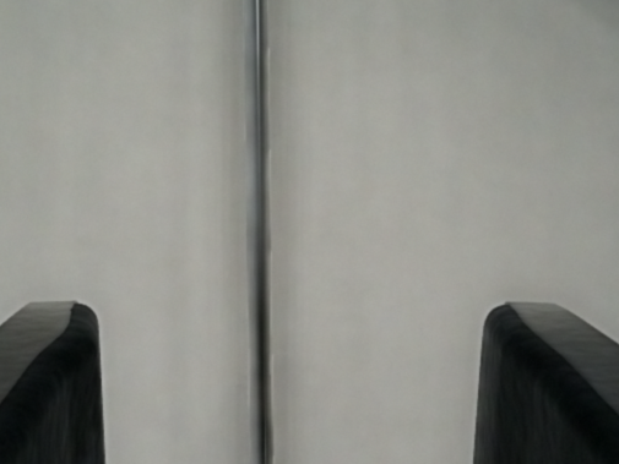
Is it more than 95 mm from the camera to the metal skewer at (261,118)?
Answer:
Yes.
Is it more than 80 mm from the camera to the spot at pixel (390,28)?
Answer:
Yes.
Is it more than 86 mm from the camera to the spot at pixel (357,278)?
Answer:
Yes.
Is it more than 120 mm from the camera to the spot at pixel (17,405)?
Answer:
No.
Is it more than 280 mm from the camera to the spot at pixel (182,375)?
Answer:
No.
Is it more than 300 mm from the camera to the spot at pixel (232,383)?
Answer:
No.
